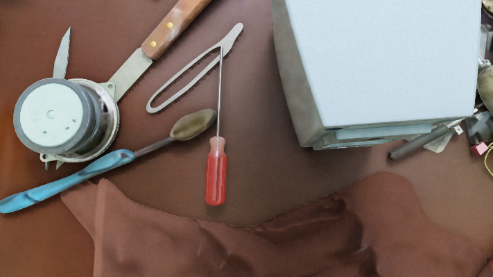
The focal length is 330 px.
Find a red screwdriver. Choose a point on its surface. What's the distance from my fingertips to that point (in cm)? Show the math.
Where the fingertips would meet: at (291, 272), depth ≈ 11.5 cm
Red screwdriver: at (218, 175), depth ≈ 28.1 cm
Ahead = object depth - fingertip depth = 28.1 - 11.5 = 16.6 cm
Right of the fingertips ≈ -5.4 cm
Down from the fingertips ≈ -0.7 cm
Total distance = √(ahead² + right² + down²) = √(16.6² + (-5.4)² + (-0.7)²) = 17.5 cm
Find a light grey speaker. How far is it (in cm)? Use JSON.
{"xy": [369, 16], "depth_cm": 14.9}
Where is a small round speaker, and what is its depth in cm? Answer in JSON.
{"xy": [40, 123], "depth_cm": 26.1}
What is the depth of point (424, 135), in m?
0.287
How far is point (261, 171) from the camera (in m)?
0.296
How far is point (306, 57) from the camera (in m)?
0.147
